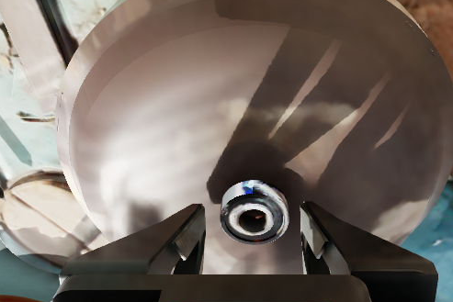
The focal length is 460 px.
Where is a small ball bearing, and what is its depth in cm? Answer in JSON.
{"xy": [262, 234], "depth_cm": 19.1}
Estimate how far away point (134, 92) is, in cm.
17.4
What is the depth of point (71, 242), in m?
0.274
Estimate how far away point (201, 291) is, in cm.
10.0
